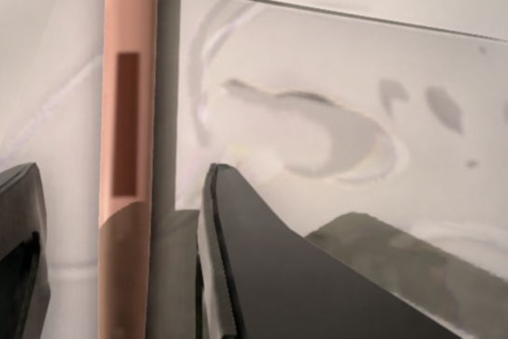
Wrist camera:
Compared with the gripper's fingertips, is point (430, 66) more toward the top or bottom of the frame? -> Point (430, 66) is closer to the top edge than the gripper's fingertips.
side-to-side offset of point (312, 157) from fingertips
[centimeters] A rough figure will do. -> 4 cm right or so.
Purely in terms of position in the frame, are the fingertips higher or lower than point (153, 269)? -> The fingertips are higher in the frame.
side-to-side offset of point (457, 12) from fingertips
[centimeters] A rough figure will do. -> 7 cm right or so.
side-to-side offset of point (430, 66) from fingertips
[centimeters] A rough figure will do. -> 6 cm right or so.
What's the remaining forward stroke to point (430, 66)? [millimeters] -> Estimated 43 mm.
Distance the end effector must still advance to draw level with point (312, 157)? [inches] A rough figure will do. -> Point (312, 157): 1 in.
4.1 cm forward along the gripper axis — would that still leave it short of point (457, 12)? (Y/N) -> Y
